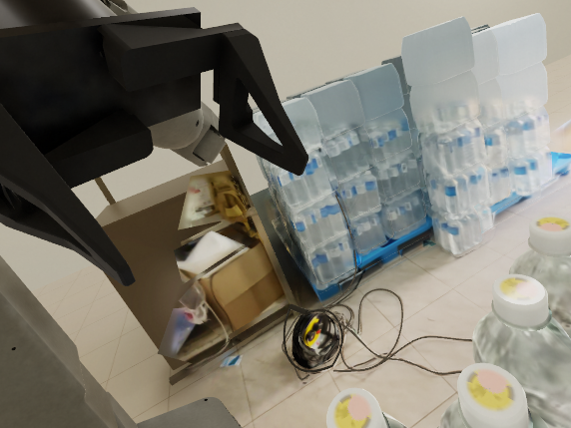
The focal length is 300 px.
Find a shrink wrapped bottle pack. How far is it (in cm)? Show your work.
Pixel: (439, 111)
Opposite edges: (434, 26), (457, 214)
Apparent span = √((457 − 434)² + (214 − 26)²) = 189 px
Actual span ≈ 93.9 cm
Distance from the camera = focal length × actual span / apparent span = 300 × 93.9 / 189 = 149.0 cm
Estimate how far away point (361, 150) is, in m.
1.61
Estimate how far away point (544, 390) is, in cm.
17.4
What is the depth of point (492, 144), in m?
1.65
